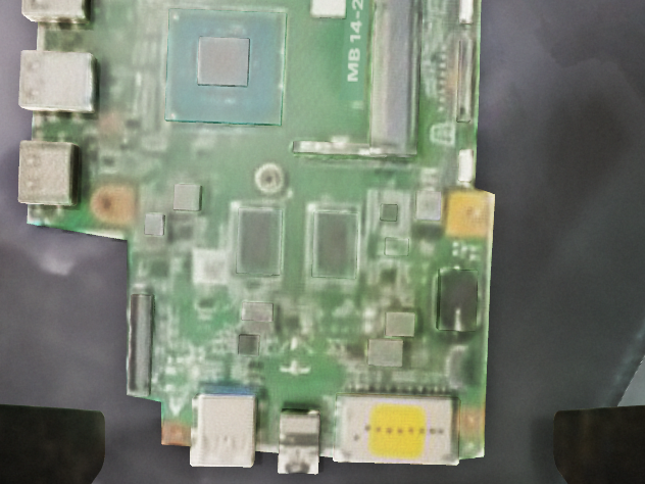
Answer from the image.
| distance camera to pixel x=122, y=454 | 4.8 inches. |
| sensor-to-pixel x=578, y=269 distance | 4.8 inches. |
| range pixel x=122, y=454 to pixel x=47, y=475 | 1.9 inches. |
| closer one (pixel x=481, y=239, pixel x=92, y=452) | Pixel x=92, y=452. |
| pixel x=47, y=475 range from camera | 3.1 inches. |
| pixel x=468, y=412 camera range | 4.7 inches. |
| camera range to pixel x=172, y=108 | 4.7 inches. |
